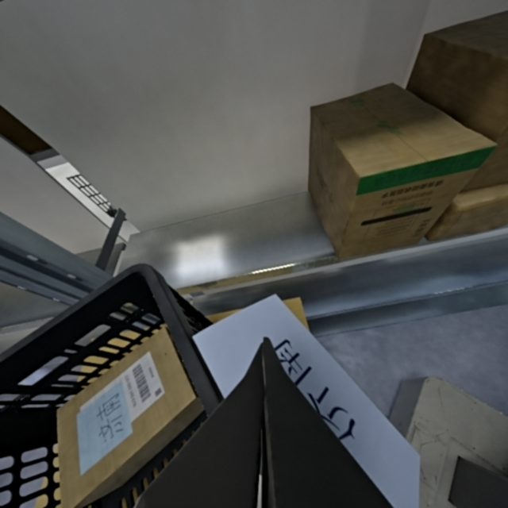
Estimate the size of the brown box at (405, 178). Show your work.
True size ≈ 25.7 cm
Edges: (378, 86), (423, 236)
Apparent size = √((423 − 378)² + (236 − 86)²) = 157 px
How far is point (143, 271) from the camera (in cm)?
25.5
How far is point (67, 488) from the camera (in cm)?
25.6
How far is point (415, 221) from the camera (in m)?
0.295
